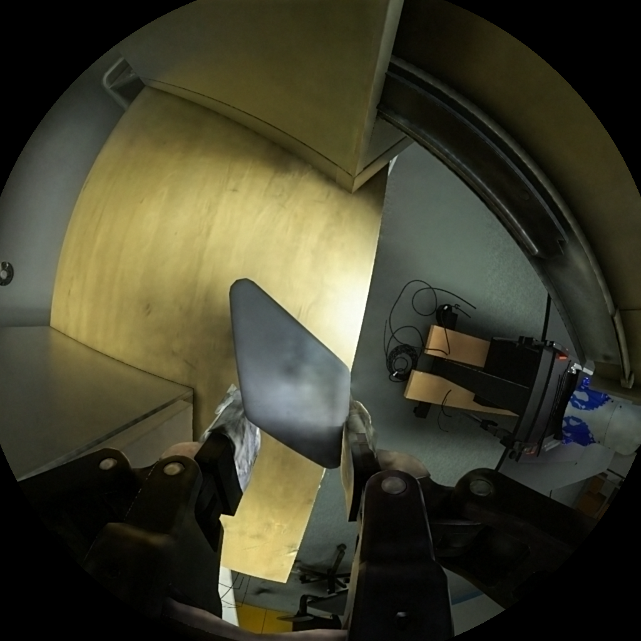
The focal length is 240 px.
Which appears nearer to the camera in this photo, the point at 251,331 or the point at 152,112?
the point at 251,331

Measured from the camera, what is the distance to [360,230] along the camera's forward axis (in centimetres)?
26.9

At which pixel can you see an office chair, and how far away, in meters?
(341, 554), 1.082 meters

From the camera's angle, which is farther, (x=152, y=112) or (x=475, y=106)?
(x=152, y=112)

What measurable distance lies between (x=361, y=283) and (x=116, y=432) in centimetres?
29.2

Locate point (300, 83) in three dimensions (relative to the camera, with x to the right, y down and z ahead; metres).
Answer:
(-0.018, -0.209, 0.133)

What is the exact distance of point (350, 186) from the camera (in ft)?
0.819

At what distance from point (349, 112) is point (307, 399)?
208 millimetres

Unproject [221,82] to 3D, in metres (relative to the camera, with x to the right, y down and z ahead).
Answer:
(-0.131, -0.316, 0.180)

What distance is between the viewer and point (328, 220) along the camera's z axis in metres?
0.269

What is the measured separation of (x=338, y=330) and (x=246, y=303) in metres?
0.204

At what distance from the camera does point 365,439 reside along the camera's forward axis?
2.36 inches

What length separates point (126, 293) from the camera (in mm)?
275

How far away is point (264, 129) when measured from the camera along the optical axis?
25.1 cm

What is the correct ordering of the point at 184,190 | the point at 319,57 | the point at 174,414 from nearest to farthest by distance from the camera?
the point at 319,57 → the point at 174,414 → the point at 184,190

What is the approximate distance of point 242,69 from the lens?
0.140 m

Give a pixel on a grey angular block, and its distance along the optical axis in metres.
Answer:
(285, 399), 0.069 metres

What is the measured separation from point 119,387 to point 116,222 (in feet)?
0.928

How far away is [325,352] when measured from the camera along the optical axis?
2.81 inches
